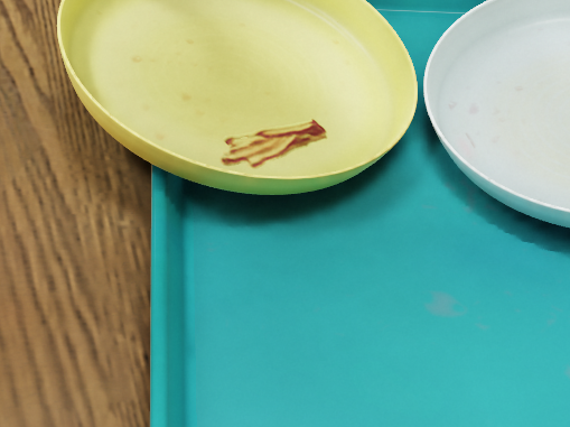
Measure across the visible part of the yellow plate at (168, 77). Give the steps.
Physical size ≈ 18.5 cm
Edge pixels: (59, 8), (409, 125)
Size in pixels = √((409 - 59)² + (125 - 8)²) = 369 px
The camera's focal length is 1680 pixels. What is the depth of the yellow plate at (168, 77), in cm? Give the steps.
Distance from the camera = focal length · physical size / size in pixels = 1680 · 18.5 / 369 = 84.2 cm
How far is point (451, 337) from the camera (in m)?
0.761
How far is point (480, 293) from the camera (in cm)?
78.3
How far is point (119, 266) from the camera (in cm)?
77.9
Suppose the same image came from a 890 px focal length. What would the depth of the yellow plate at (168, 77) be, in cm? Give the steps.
Distance from the camera = focal length · physical size / size in pixels = 890 · 18.5 / 369 = 44.6 cm
